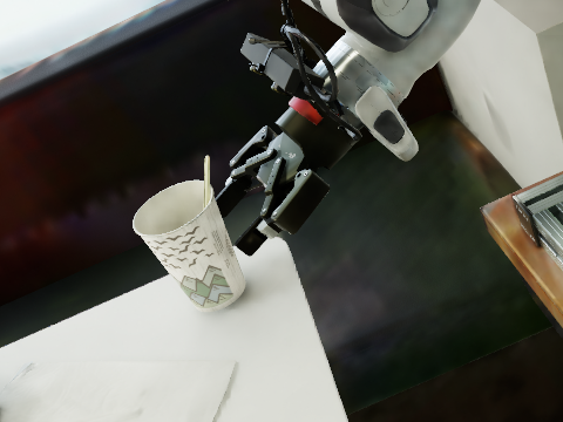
The spot at (2, 103) lies at a distance from the paper cup at (205, 245) of about 0.77 m.
Of the spot at (148, 310) and the spot at (165, 152), the shallower in depth is the spot at (148, 310).
Looking at the paper cup at (205, 245) and the spot at (60, 110), the camera sits closer to the paper cup at (205, 245).
The range from the camera to the spot at (103, 280) is 1.51 m.
The spot at (365, 301) is at a depth of 1.22 m.
